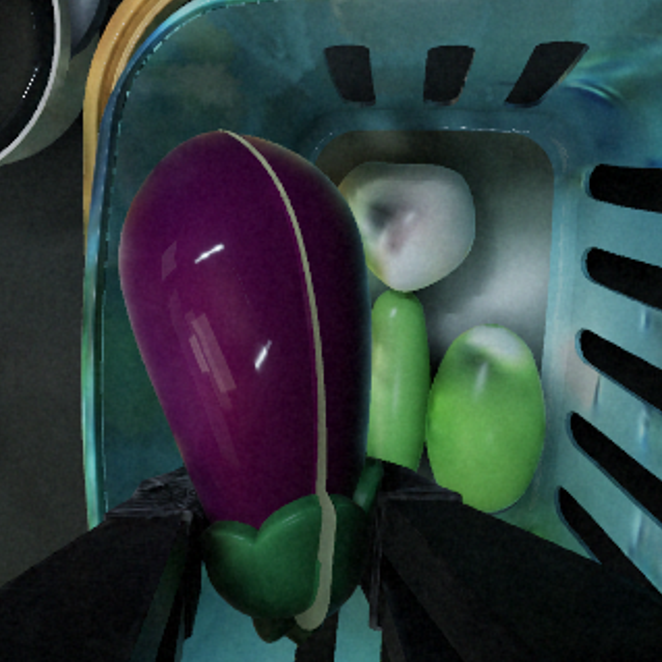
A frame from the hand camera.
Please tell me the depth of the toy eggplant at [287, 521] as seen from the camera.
4.4 in
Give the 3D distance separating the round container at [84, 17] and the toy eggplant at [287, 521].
8.8 in
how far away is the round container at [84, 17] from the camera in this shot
10.4 in
